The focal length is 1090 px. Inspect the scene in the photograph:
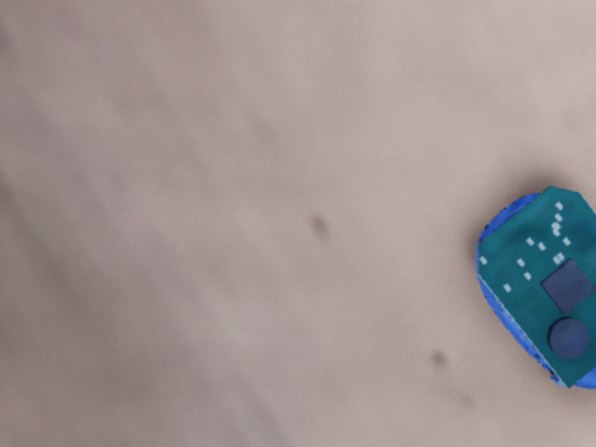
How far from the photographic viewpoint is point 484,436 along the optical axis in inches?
9.56

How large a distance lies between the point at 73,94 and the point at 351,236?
0.067 meters

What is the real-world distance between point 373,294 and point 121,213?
0.057 metres

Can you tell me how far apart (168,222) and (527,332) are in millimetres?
81

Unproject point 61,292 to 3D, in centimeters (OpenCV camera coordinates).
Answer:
(-5.0, 1.5, 23.6)

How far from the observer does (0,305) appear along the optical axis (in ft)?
0.772

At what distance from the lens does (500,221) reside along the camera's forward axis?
0.238m

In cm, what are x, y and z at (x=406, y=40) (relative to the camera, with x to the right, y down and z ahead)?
(2.4, -4.0, 23.8)

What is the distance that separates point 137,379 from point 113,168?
0.150 feet

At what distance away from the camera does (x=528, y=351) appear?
24.0 centimetres

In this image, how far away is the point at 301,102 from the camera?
237 millimetres

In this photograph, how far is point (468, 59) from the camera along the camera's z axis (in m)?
0.239

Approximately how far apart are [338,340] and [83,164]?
0.067 metres

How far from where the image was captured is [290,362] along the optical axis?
239 millimetres

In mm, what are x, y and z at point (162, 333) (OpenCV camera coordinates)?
(-29, 24, 238)

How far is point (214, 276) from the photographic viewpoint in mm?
238

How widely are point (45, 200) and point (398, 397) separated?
0.288ft

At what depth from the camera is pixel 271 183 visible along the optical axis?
0.237m
